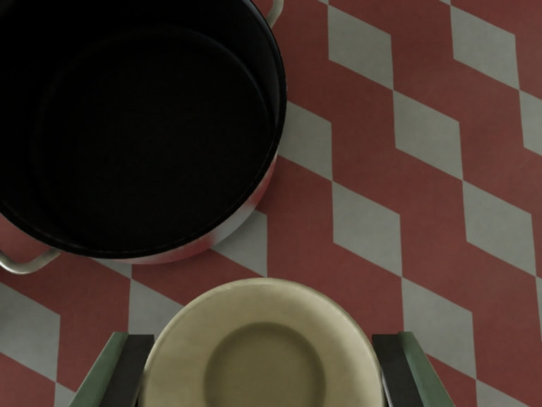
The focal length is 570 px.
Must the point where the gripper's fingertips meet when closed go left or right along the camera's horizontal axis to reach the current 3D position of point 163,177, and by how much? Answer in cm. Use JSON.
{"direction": "left", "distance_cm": 7.0}

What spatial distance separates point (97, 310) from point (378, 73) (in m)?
0.248

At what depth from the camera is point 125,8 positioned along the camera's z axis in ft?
1.231

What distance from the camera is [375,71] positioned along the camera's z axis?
0.398 metres

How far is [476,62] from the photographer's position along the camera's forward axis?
40.1 centimetres

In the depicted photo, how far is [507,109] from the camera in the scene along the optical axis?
1.295 ft

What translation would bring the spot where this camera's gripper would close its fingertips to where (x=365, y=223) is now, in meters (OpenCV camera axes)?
(0.065, -0.032, 0.202)

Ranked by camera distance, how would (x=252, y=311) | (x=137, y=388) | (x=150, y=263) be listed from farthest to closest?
(x=150, y=263), (x=252, y=311), (x=137, y=388)

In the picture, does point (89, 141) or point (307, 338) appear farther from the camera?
point (89, 141)

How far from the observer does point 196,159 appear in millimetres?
384

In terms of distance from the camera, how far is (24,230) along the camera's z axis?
0.950 ft

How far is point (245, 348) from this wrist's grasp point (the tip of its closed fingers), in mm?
62

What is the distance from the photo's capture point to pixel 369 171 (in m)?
0.386

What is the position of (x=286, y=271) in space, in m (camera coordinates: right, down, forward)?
(0.010, 0.045, 0.373)

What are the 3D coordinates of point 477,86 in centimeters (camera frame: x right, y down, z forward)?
(14.4, -8.1, 39.7)

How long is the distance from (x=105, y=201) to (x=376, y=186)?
181 millimetres

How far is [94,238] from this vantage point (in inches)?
14.70

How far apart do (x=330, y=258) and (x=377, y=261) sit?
31 millimetres

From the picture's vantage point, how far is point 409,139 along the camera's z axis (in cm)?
39.0

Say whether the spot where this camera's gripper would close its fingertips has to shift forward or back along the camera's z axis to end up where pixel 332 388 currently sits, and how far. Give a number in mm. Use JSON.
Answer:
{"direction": "forward", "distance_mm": 37}

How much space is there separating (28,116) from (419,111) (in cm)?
26.5

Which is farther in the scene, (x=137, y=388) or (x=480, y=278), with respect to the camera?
(x=480, y=278)

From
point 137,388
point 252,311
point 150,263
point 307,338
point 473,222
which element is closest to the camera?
point 137,388

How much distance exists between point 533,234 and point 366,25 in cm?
18.3

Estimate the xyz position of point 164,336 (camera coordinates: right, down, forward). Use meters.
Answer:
(-0.029, 0.036, 0.154)

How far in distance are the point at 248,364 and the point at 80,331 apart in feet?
0.562

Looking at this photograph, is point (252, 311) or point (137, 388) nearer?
point (137, 388)
